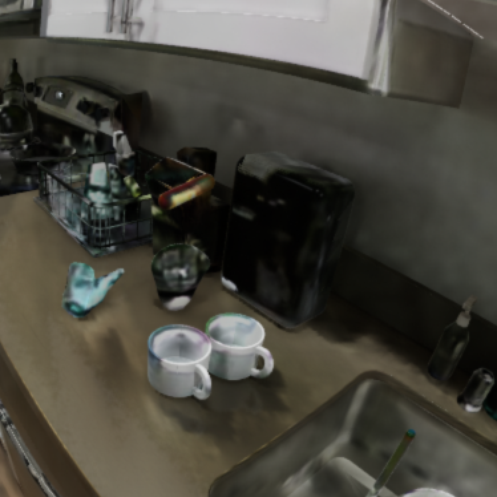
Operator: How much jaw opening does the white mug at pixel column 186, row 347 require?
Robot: 8.4 centimeters
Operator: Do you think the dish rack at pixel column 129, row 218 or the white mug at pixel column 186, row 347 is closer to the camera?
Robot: the white mug
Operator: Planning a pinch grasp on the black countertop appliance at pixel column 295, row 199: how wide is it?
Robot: 20.8 centimeters
